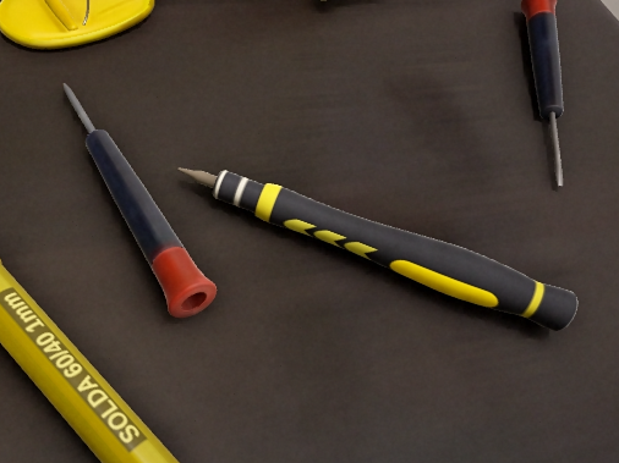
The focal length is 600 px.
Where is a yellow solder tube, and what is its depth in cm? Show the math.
Position in the image: (61, 364)
Edges: (45, 395), (87, 360)
Size in the image = sqrt((87 - 45)**2 + (395 - 360)**2) = 55 px
Actual size ~ 1.4 cm
Depth = focal length * actual size / size in the image = 600 * 1.4 / 55 = 15.3 cm
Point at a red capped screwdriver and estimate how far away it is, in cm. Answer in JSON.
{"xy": [537, 36], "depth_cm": 28.0}
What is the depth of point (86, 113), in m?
0.23
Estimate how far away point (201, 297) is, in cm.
18.7
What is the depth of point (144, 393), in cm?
17.5
